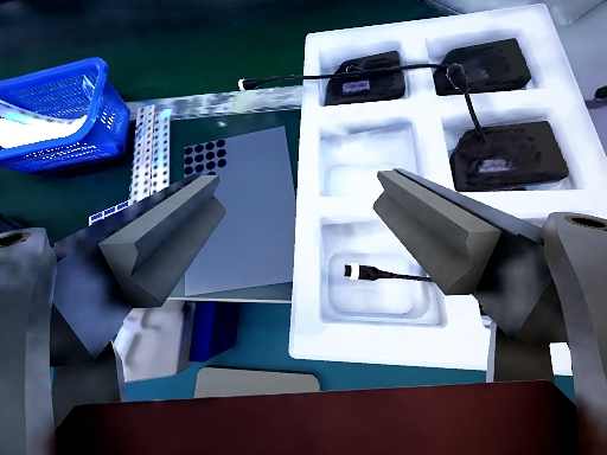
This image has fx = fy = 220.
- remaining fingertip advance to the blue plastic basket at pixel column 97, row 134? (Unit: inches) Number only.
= 11.3
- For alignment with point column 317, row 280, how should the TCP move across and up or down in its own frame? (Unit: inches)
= 0.8 to the right, 5.2 down
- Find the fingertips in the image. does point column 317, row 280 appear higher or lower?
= lower
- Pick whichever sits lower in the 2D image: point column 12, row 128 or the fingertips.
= the fingertips
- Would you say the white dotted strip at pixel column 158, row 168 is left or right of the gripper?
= left
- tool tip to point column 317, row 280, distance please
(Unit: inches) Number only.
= 6.0
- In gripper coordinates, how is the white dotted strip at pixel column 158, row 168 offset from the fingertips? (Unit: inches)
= 9.7 to the left, 2.1 down, 11.6 forward
